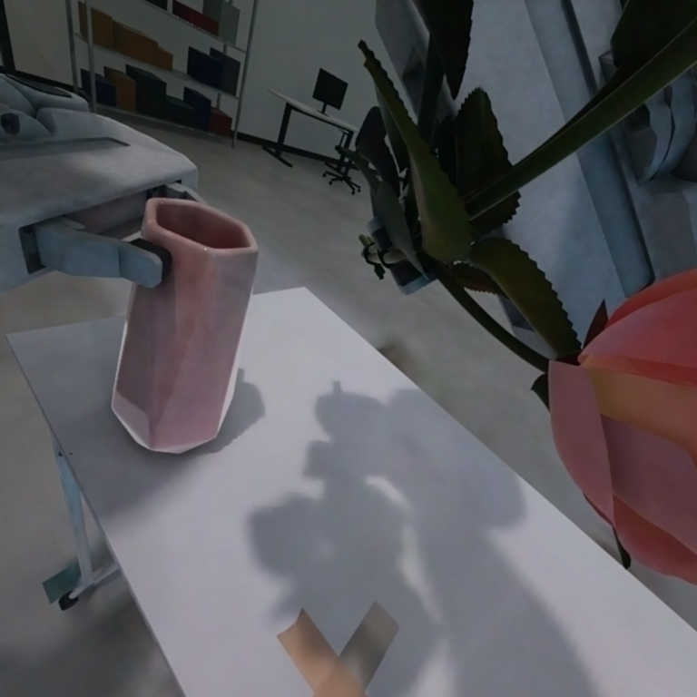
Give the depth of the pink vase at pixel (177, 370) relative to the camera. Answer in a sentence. From where the picture was taken, the pink vase at pixel (177, 370) is about 21.0 cm away.
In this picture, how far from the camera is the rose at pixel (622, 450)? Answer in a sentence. The photo places the rose at pixel (622, 450) at a depth of 5.1 cm.
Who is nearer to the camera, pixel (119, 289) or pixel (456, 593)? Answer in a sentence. In the depth comparison of pixel (119, 289) and pixel (456, 593), the closer one is pixel (456, 593).
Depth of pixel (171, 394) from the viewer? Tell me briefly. The photo places pixel (171, 394) at a depth of 22.2 cm.
